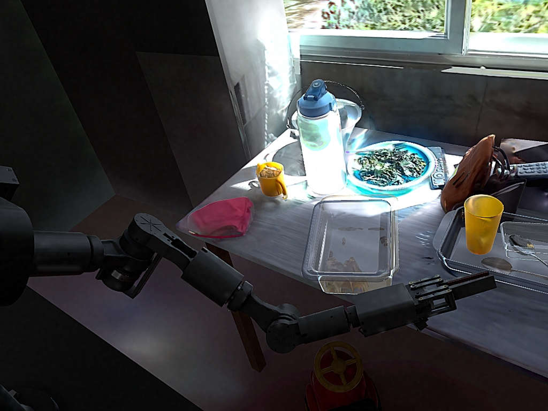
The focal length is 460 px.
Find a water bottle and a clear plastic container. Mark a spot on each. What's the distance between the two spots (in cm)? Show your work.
Water bottle: pixel (325, 130), depth ≈ 114.9 cm
Clear plastic container: pixel (367, 238), depth ≈ 98.9 cm
Offset in the image plane ≈ 26.8 cm
Depth offset = 114.9 − 98.9 = 16.0 cm
Straight-line distance = √(offset in the image plane² + depth offset²) = √(26.8² + 16.0²) = 31.2 cm
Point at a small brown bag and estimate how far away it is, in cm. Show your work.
Pixel: (472, 166)
Opposite edges: (442, 191), (504, 153)
Size in the image = √((504 − 442)² + (191 − 153)²) = 73 px
Physical size ≈ 17.0 cm
Depth = focal length × physical size ÷ size in the image = 460 × 17.0 ÷ 73 = 107.1 cm
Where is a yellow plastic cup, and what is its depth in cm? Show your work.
Pixel: (481, 208)
Opposite edges: (483, 194), (483, 254)
Size in the image = 254 − 194 = 60 px
Physical size ≈ 13.0 cm
Depth = focal length × physical size ÷ size in the image = 460 × 13.0 ÷ 60 = 99.7 cm
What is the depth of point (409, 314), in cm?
75.6
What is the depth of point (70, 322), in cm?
35.2
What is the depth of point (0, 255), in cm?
17.3
